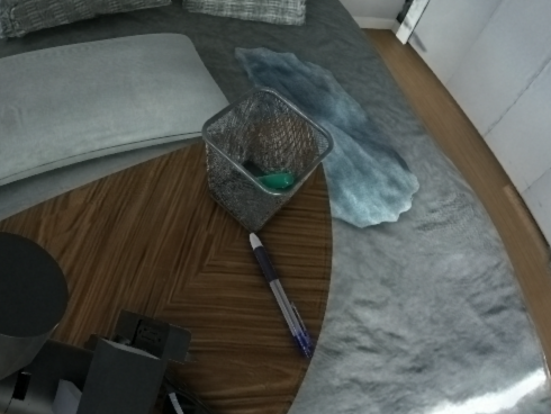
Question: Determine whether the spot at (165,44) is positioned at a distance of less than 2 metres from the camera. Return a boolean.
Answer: true

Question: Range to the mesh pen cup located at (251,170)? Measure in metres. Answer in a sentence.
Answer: From the lens, the mesh pen cup located at (251,170) is about 0.49 metres away.

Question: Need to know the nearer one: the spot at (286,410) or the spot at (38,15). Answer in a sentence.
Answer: Of the spot at (286,410) and the spot at (38,15), the lower depth value goes to the spot at (286,410).

